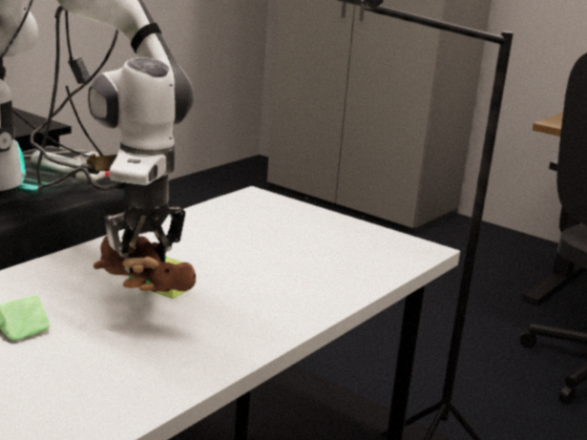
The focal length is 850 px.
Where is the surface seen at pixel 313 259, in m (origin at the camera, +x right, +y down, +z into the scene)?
(0.043, 0.084, 1.822)

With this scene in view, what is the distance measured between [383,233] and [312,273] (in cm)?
30.6

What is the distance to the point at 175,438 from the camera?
94.82 inches

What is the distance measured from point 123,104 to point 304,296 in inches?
21.31

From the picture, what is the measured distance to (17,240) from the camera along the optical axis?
5.688 ft

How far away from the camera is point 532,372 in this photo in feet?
9.609

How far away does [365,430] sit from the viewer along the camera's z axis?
2.522 m

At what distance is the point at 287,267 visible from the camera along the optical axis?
1.770 metres

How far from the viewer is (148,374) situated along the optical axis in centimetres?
133.8

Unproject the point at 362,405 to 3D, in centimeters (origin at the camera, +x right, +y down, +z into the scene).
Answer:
(21.4, 57.9, 265.1)

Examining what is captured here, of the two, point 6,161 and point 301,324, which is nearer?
point 301,324

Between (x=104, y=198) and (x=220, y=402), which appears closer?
(x=220, y=402)

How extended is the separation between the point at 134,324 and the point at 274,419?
3.773ft

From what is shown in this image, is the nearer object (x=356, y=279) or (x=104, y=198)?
(x=356, y=279)

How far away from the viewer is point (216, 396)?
1.307 meters

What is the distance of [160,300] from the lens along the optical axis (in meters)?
1.586

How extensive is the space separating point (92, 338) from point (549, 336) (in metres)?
2.038
